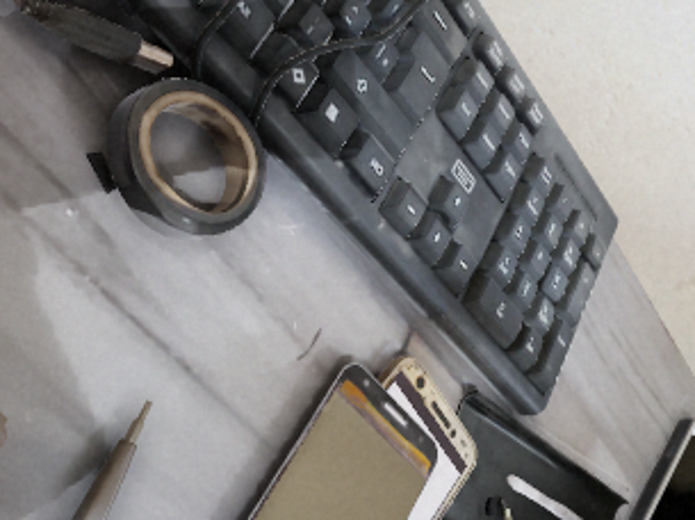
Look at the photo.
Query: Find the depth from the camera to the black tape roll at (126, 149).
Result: 9.5 in.
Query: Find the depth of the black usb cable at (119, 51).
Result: 9.6 in.
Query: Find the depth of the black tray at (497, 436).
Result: 15.1 in.
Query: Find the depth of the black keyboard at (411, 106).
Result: 12.3 in.
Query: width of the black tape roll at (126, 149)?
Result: 2.0 in.
